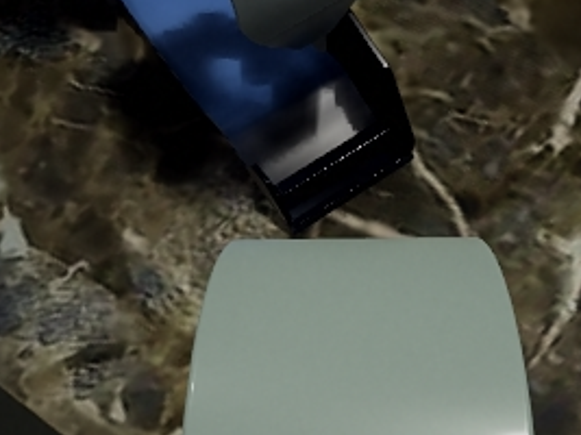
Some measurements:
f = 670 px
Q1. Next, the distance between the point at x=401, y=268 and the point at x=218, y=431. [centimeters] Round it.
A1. Roughly 4 centimetres.

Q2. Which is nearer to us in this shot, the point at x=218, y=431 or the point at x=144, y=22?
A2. Closer: the point at x=218, y=431

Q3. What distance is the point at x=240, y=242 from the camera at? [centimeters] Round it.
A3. It's about 13 centimetres away.

